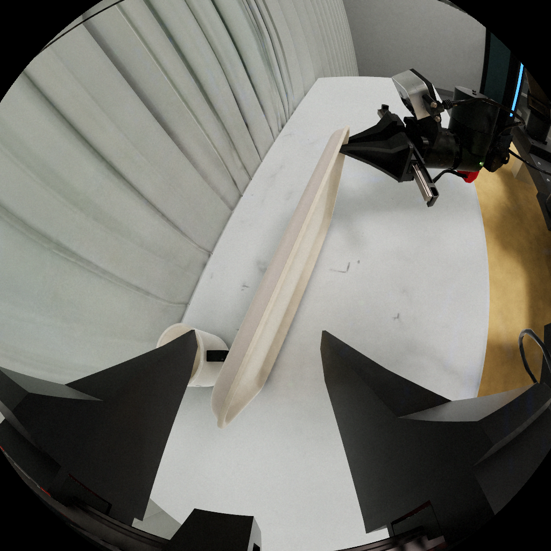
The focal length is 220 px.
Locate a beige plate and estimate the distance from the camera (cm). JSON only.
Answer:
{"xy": [302, 257], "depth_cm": 28.3}

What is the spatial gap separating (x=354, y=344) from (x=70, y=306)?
39.6 cm

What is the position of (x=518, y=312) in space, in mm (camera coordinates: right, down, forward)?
(436, 66, 225)

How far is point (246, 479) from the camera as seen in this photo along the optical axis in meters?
0.248

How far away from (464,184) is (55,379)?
0.796 meters

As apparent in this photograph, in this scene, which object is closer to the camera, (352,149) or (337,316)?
(352,149)

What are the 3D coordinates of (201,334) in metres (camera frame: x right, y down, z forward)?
(-0.105, 0.084, 0.300)

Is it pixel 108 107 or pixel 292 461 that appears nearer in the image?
pixel 108 107

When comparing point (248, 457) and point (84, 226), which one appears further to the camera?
point (248, 457)

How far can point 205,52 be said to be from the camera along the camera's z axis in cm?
26.5

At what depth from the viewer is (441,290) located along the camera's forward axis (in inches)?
11.02

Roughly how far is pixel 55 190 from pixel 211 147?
295 mm

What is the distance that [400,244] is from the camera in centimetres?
33.3

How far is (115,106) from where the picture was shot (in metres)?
0.187

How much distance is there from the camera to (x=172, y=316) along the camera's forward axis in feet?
1.255

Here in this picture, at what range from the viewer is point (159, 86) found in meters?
0.228

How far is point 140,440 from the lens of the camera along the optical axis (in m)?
0.046

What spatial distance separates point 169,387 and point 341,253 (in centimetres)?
33.8
